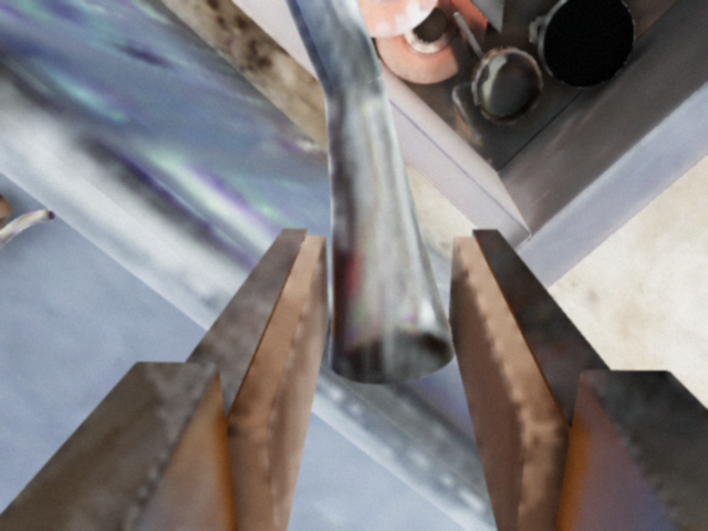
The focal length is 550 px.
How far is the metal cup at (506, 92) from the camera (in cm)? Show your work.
True span ≈ 3.6 cm
Edge pixels: (506, 45), (506, 125)
Span in pixels = 125 − 45 = 80 px
Depth = focal length × true span ÷ span in pixels = 550 × 3.6 ÷ 80 = 24.8 cm
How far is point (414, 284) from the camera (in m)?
0.077
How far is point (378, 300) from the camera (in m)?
0.076
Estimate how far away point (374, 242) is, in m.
0.075
